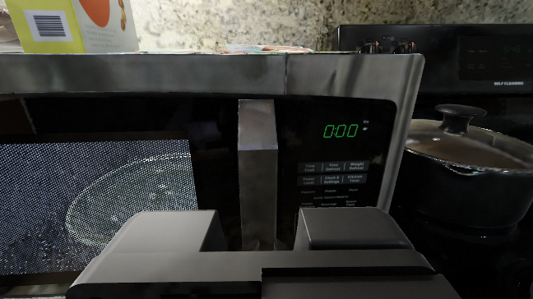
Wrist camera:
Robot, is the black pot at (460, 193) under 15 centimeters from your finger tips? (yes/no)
no
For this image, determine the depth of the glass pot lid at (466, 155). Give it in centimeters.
about 26.9 centimeters
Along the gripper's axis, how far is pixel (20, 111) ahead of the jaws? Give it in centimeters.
about 2.9 centimeters
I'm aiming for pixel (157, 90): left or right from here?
left
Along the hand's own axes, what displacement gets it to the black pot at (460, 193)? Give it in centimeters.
right: 24.3 centimeters / down: 4.4 centimeters / forward: 11.1 centimeters
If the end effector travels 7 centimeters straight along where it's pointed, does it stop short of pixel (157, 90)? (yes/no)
no
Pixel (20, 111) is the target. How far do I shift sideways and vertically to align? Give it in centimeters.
left: 16.4 centimeters / up: 8.7 centimeters
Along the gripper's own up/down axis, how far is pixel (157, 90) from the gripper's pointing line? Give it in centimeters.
up: 10.0 centimeters
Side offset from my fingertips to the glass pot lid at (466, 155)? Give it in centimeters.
right: 25.6 centimeters
